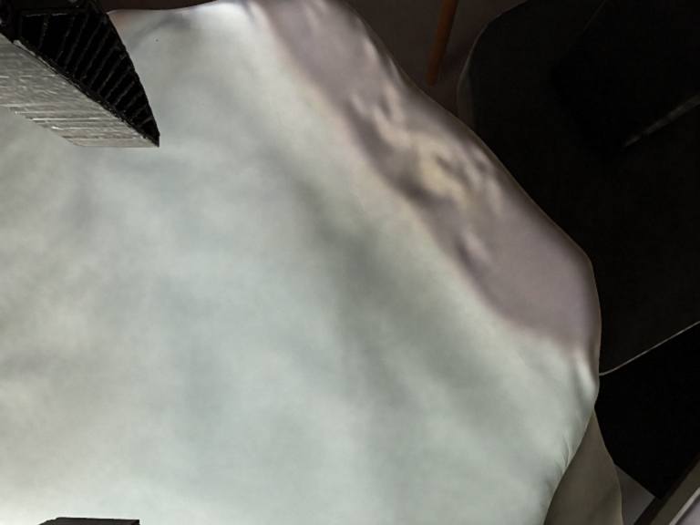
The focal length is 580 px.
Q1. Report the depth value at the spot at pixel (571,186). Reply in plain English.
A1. From where the picture was taken, the spot at pixel (571,186) is about 91.7 centimeters away.

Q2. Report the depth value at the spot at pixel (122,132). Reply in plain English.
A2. From where the picture was taken, the spot at pixel (122,132) is about 16.2 centimeters away.

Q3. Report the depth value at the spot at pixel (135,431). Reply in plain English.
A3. From where the picture was taken, the spot at pixel (135,431) is about 26.9 centimeters away.

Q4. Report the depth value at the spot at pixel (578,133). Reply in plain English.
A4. From where the picture was taken, the spot at pixel (578,133) is about 92.6 centimeters away.

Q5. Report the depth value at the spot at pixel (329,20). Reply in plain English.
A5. From where the picture was taken, the spot at pixel (329,20) is about 28.9 centimeters away.

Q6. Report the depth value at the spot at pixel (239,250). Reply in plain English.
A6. From where the picture was taken, the spot at pixel (239,250) is about 27.6 centimeters away.

